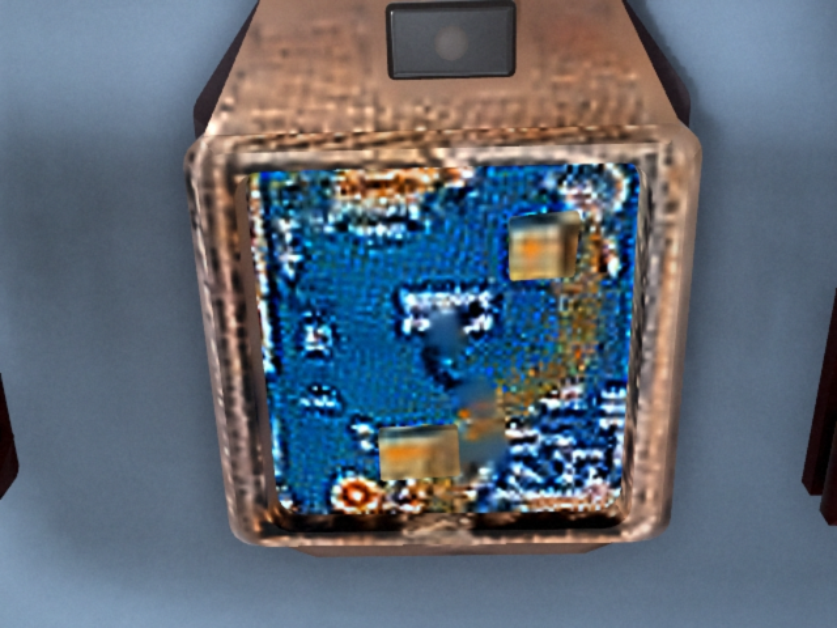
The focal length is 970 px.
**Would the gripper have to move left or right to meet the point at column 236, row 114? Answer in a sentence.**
Relative to my fingers, the point at column 236, row 114 is on my left.

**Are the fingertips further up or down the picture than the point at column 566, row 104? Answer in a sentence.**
The fingertips are further down in the picture.

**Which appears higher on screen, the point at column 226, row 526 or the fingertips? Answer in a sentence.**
In the photo, the fingertips appear higher than the point at column 226, row 526.

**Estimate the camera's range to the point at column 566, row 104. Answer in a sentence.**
In this image, the depth of the point at column 566, row 104 is roughly 7.6 cm.

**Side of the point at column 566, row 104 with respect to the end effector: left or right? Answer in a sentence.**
To grasp the point at column 566, row 104, the jaws have to slide right.

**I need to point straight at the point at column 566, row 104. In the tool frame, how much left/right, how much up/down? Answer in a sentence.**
The sideways and vertical offset from the gripper's axis to the point at column 566, row 104 is 1.2 cm right and 1.9 cm up.

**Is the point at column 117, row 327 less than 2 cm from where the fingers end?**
no

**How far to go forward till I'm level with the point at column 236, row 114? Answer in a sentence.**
Projected onto the approach axis, the distance from the fingertips to the point at column 236, row 114 comes to 0.7 cm.

